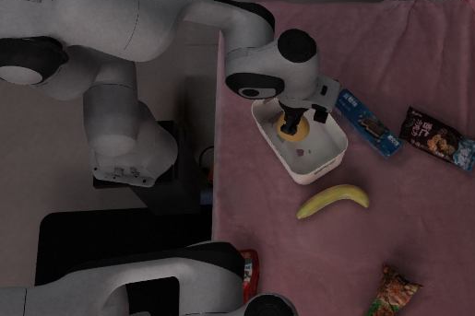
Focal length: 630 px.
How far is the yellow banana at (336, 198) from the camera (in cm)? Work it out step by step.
Physical size ≈ 16.2 cm
Opposite edges: (302, 205), (367, 193)
Apparent size = sqrt((367 - 302)^2 + (205 - 193)^2) = 66 px
Depth = focal length * physical size / apparent size = 630 * 16.2 / 66 = 154.6 cm
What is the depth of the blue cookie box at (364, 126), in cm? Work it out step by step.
Physical size ≈ 6.1 cm
Opposite edges: (358, 133), (374, 116)
Apparent size = sqrt((374 - 358)^2 + (133 - 116)^2) = 23 px
Depth = focal length * physical size / apparent size = 630 * 6.1 / 23 = 167.1 cm
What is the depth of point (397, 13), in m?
1.77
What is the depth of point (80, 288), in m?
0.85
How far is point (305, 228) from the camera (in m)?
1.57
